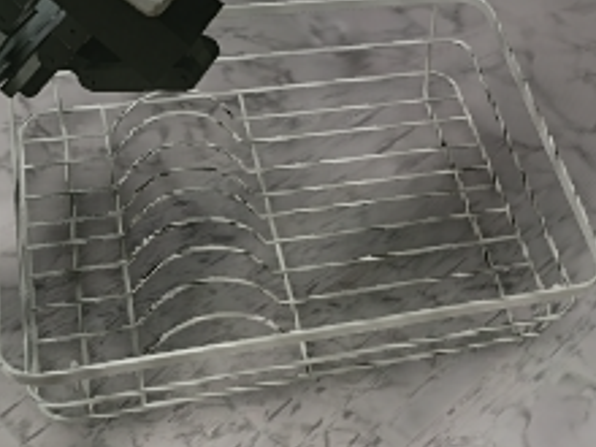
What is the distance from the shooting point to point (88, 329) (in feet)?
2.375

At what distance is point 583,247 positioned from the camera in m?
0.789

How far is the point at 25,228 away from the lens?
0.753 meters

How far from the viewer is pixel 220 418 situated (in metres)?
0.684

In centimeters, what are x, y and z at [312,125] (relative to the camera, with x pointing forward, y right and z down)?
(85.7, 1.5, -8.4)

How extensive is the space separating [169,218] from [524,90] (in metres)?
0.294

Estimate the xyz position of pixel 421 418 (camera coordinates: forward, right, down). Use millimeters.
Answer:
(689, 88, 138)

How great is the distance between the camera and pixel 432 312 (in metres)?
0.627

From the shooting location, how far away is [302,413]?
68.9 cm

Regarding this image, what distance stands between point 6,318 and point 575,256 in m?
0.434

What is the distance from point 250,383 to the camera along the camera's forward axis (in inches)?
27.62

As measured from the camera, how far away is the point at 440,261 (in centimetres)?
77.4

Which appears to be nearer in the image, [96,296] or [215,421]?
[215,421]

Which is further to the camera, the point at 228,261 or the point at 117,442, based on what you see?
the point at 228,261

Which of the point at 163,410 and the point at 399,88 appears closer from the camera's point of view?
the point at 163,410

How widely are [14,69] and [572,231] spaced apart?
489 mm

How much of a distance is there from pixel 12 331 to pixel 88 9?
0.447m
